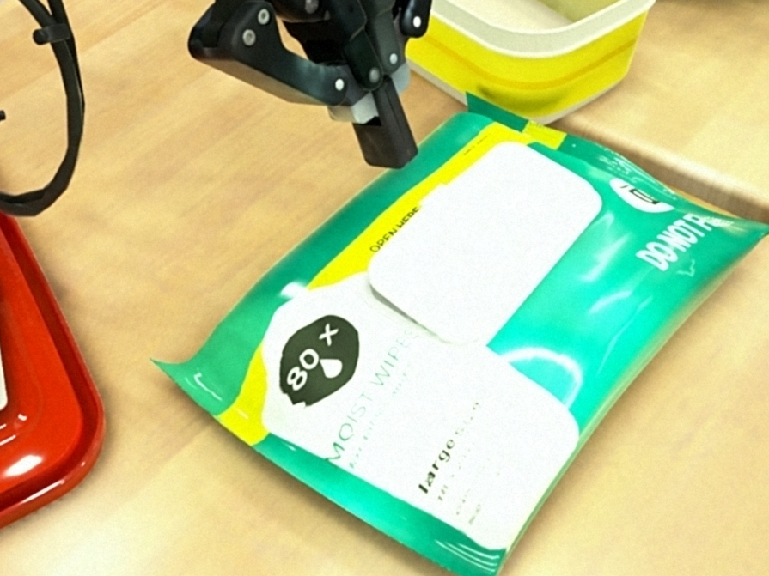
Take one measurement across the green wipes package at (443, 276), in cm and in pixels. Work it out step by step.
Real span ≈ 14.2 cm
Edges: (348, 199), (608, 410)
Apparent span = sqrt((608 - 348)^2 + (410 - 199)^2) = 335 px
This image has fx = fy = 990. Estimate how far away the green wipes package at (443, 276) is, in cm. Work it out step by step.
Distance = focal length * real span / apparent span = 990 * 14.2 / 335 = 42.0 cm
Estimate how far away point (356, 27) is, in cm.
36.6
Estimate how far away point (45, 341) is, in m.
0.440
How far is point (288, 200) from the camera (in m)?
0.513
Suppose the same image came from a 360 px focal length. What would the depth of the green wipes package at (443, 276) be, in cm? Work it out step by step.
Distance = focal length * real span / apparent span = 360 * 14.2 / 335 = 15.3 cm
